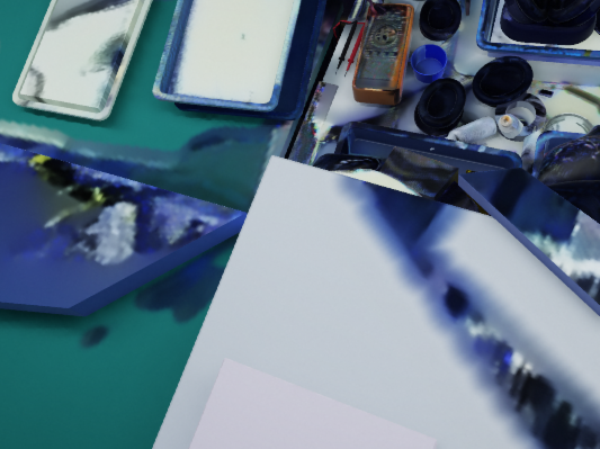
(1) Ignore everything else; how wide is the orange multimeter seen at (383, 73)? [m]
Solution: 0.09 m.
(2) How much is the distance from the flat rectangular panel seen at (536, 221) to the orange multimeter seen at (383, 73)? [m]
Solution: 0.46 m.
